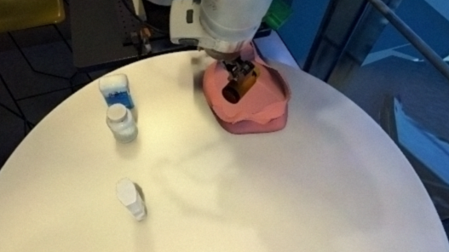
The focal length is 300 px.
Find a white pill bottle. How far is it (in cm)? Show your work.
Pixel: (129, 133)
Edge pixels: (111, 131), (135, 122)
Size in pixels = sqrt((135 - 111)**2 + (131 - 122)**2) = 26 px
Actual size ~ 5.1 cm
Depth = focal length * actual size / size in pixels = 300 * 5.1 / 26 = 58.8 cm
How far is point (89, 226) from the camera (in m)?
0.56
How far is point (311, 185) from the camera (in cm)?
62.2
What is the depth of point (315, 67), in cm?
178.5
